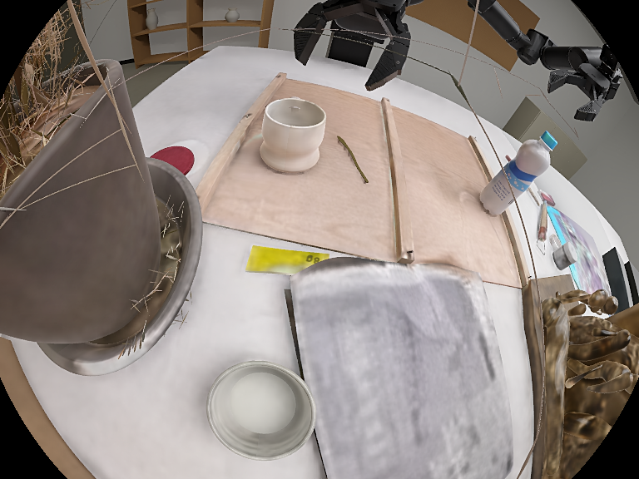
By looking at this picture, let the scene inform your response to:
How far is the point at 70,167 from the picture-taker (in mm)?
63

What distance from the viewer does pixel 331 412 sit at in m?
0.177

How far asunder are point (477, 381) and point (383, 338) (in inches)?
6.32

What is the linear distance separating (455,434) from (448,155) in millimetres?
526

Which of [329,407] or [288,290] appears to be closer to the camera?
[329,407]

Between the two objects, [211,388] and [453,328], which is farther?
[453,328]

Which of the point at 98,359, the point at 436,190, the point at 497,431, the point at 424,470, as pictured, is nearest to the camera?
the point at 98,359

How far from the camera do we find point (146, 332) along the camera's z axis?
159mm

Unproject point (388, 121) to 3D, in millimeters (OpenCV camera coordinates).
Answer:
(148, -250, 453)

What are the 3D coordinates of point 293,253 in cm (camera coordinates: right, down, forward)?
(-2.9, 1.5, 26.8)

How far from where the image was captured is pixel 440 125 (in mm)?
551

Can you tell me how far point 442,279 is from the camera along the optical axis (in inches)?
11.24

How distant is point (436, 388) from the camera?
0.208m

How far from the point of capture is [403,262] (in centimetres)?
28.9

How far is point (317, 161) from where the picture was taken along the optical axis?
0.358 m

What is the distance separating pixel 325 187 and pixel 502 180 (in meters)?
0.330
